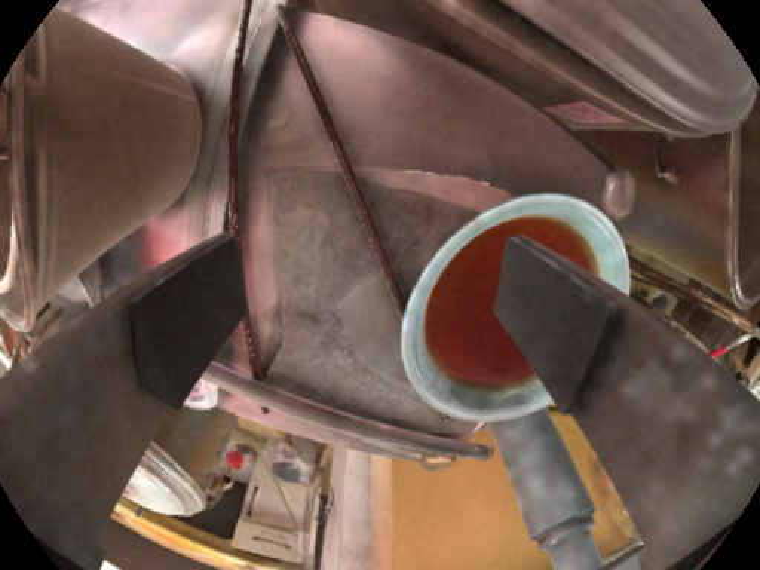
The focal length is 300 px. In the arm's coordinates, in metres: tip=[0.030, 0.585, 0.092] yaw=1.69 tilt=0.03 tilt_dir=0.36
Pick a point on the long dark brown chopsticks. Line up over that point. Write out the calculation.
Long dark brown chopsticks: pixel (239, 40)
Where the gripper would land: (372, 215)
Error right in the picture ≈ -0.081 m
Error up in the picture ≈ 0.117 m
Picture right, in the arm's axes = (cos(yaw), sin(yaw)) = (cos(1.69), sin(1.69)) = (-0.119, 0.993)
Picture up, in the arm's axes = (-sin(yaw), cos(yaw)) = (-0.993, -0.119)
Move = error right × picture right + error up × picture up = -0.081 × (-0.119, 0.993) + 0.117 × (-0.993, -0.119) = (-0.107, -0.094) m
New position = tip + move = (0.030, 0.585) + (-0.107, -0.094) = (-0.077, 0.491) m
Length of the move = √((-0.107)² + (-0.094)²) = 0.142 m
Already lined up (within 0.02 m)? 0.142 ≥ 0.02, so no
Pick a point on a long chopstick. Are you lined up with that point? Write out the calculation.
Long chopstick: pixel (303, 61)
Where the gripper would land: (372, 215)
Error right in the picture ≈ -0.042 m
Error up in the picture ≈ 0.098 m
Picture right, in the arm's axes = (cos(yaw), sin(yaw)) = (cos(1.69), sin(1.69)) = (-0.119, 0.993)
Picture up, in the arm's axes = (-sin(yaw), cos(yaw)) = (-0.993, -0.119)
Move = error right × picture right + error up × picture up = -0.042 × (-0.119, 0.993) + 0.098 × (-0.993, -0.119) = (-0.092, -0.053) m
New position = tip + move = (0.030, 0.585) + (-0.092, -0.053) = (-0.062, 0.532) m
Length of the move = √((-0.092)² + (-0.053)²) = 0.106 m
Lined up (within 0.02 m)? 0.106 ≥ 0.02, so no
